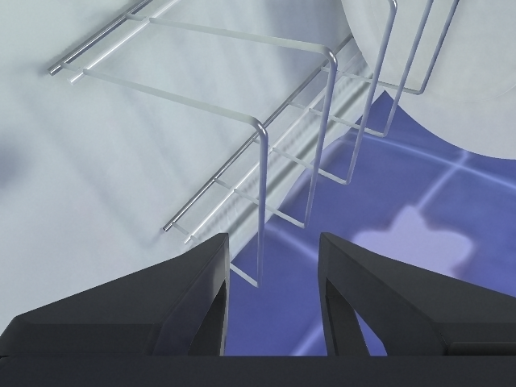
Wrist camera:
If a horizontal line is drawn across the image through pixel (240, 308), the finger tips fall above it.
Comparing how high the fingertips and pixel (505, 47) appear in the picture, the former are lower.
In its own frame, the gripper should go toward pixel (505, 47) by 10.6 centimeters right and 4.3 centimeters up.
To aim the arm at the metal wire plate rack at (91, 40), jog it 7.5 centimeters left and 4.7 centimeters up.
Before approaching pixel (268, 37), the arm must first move 0.1 centimeters left and 5.3 centimeters up.
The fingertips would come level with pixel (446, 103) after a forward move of 14.4 centimeters.
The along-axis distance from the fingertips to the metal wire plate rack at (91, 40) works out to 9.3 centimeters.
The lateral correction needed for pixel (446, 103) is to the right.
